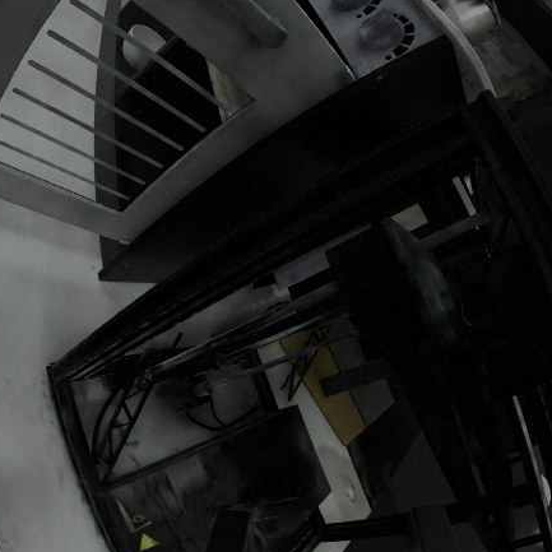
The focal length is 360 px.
The forward offset of the toy oven door at 83,74 from the gripper's fingertips along the approach axis is 16.9 centimeters.
Pointing the fingers straight at the toy oven door at 83,74 calls for a shift of 19.3 centimeters left and 20.0 centimeters up.
Aligning the fingers with pixel 485,7, as seen in the wrist camera, takes a vertical move of 28.5 centimeters up.
Measured from the camera, pixel 485,7 is 24.8 centimeters away.
To grasp pixel 82,477, the jaws have to slide left.
To be in line with pixel 485,7, the fingertips should slide 14.4 centimeters right.
Projected onto the approach axis, the distance from the fingertips to pixel 82,477 comes to 19.2 centimeters.
